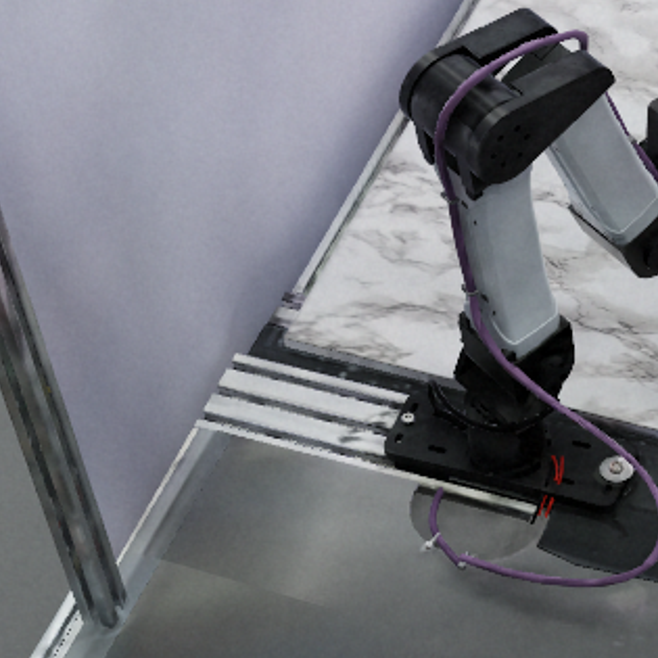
Operator: Please tell me the depth of pixel (141, 523) as seen from the camera. (in m)
Robot: approx. 2.06 m
Operator: Please tell me the depth of pixel (324, 289) as seen from the camera. (in m)
Robot: approx. 2.21 m
Operator: Please tell me the depth of pixel (650, 92) as seen from the camera. (in m)
Robot: approx. 2.32 m
Operator: Please tell me the depth of pixel (57, 95) as seen from the camera. (in m)
Robot: approx. 1.80 m
Operator: Please tell me the depth of pixel (556, 458) as seen from the camera. (in m)
Robot: approx. 2.02 m
